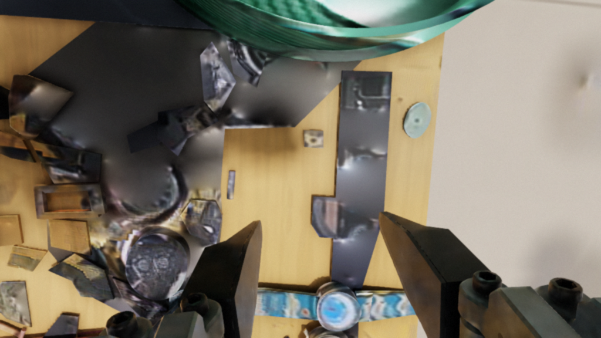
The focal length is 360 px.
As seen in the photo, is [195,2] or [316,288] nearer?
[195,2]

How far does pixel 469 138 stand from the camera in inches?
19.46

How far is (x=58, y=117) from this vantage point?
0.201 meters

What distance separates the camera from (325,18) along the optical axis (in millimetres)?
200

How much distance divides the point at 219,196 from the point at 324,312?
0.097 meters

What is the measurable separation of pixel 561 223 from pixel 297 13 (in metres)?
0.539

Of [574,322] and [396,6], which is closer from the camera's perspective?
[574,322]

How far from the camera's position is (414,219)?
23.7 centimetres

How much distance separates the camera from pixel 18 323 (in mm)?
223

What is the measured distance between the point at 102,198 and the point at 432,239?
18.4 centimetres

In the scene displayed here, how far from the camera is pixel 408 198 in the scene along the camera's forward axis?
233 millimetres

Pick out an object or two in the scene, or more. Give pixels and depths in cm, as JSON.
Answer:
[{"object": "long black strap", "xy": [339, 222], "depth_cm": 22.8}, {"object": "pale blue-green disc", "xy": [413, 121], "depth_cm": 22.1}, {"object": "small flat scrap", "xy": [23, 258], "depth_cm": 21.4}, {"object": "silver scrap", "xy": [222, 88], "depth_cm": 20.3}, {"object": "turquoise watch", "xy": [357, 307], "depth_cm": 22.7}, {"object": "grey scrap", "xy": [16, 304], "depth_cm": 21.9}]

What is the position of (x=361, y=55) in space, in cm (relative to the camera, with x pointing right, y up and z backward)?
(3.5, 6.4, -20.5)

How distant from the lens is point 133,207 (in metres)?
0.215

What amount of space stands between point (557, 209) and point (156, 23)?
0.579 m

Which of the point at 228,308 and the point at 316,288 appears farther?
the point at 316,288

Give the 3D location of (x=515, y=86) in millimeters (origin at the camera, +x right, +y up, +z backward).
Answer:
(287, 110, -487)

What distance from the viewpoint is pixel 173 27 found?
0.198m
